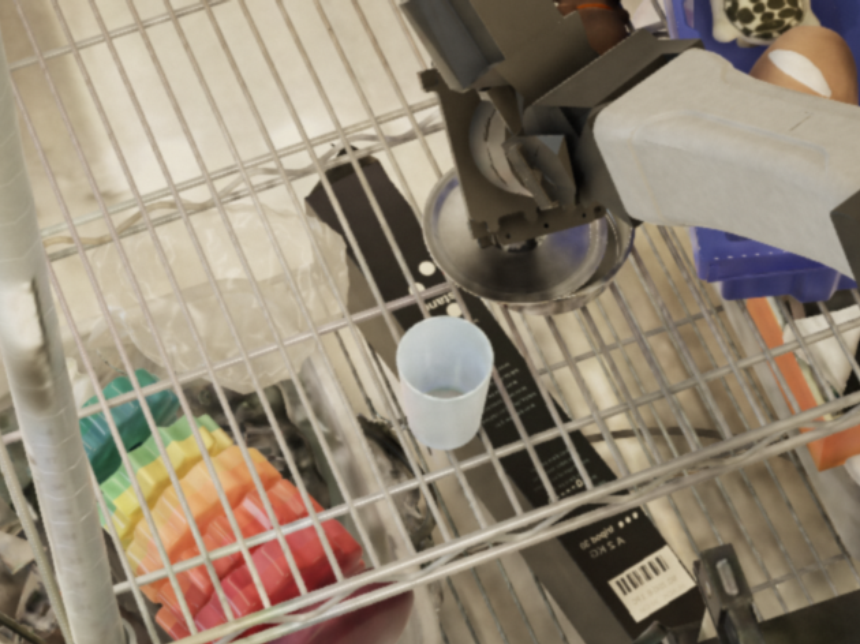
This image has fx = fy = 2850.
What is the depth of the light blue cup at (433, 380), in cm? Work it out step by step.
Physical size ≈ 4.6 cm
Edges: (398, 373), (487, 391)
Apparent size = √((487 − 398)² + (391 − 373)²) = 91 px
Depth = focal length × physical size / apparent size = 2850 × 4.6 / 91 = 144.1 cm
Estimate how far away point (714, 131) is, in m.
1.156
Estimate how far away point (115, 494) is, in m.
1.897
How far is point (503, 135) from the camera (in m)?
1.310
